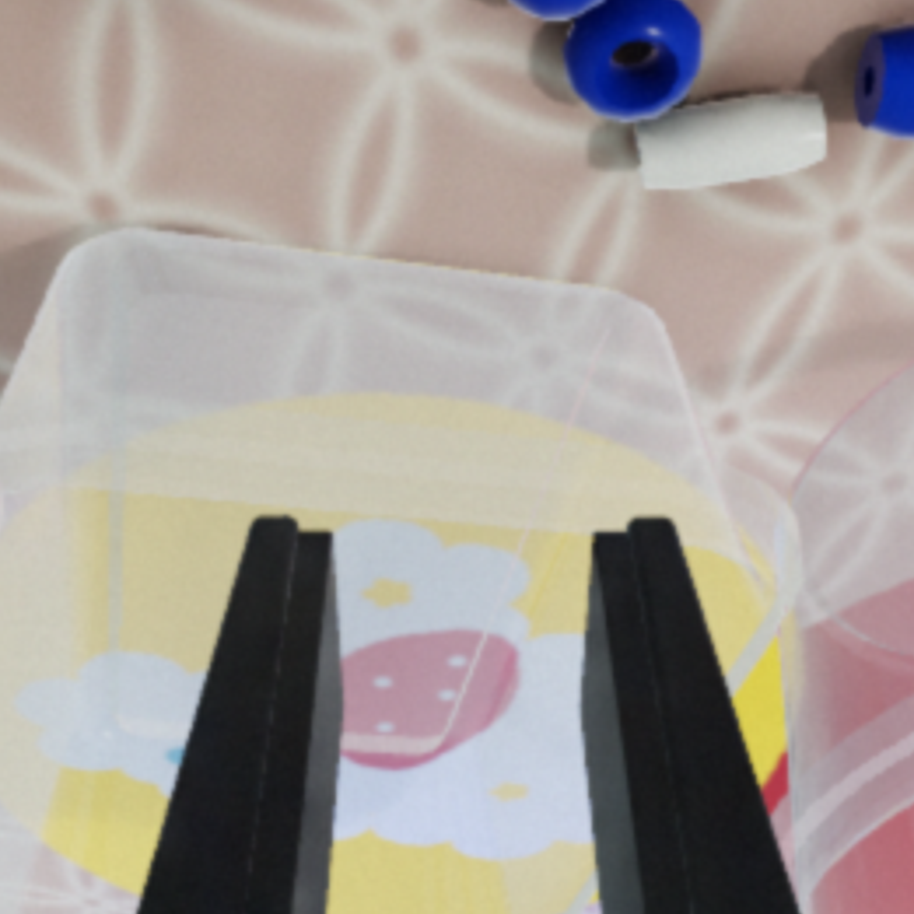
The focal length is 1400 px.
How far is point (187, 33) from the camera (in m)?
0.176
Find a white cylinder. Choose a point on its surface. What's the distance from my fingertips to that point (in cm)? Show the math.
Where the fingertips would meet: pixel (462, 620), depth ≈ 13.0 cm
White cylinder: pixel (747, 148), depth ≈ 18.0 cm
Ahead = object depth − fingertip depth = 18.0 − 13.0 = 5.0 cm
Right of the fingertips ≈ 3.7 cm
Down from the fingertips ≈ -5.6 cm
Straight-line distance = √(ahead² + right² + down²) = √(5.0² + 3.7² + (-5.6)²) = 8.4 cm
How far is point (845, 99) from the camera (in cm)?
18.7
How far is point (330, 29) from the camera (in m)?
0.176
